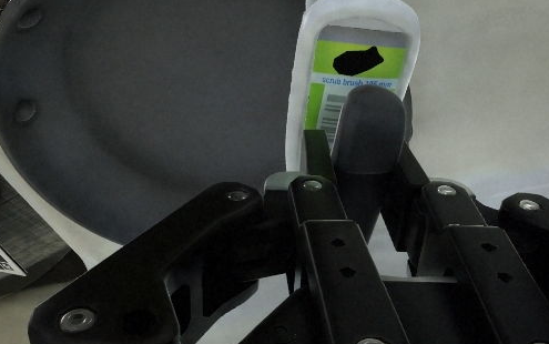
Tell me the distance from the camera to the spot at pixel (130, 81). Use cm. 28.5 centimetres
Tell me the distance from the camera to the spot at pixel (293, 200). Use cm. 12.0 centimetres
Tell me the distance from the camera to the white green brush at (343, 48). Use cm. 16.1 centimetres
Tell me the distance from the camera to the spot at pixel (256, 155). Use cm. 32.4 centimetres
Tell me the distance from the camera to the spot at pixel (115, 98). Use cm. 29.3 centimetres
